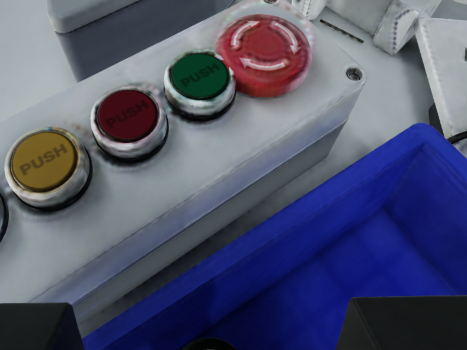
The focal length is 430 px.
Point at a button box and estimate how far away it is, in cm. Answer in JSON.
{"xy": [22, 182], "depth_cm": 14.8}
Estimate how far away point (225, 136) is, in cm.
17.2
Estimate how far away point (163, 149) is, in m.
0.17
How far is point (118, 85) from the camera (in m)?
0.18
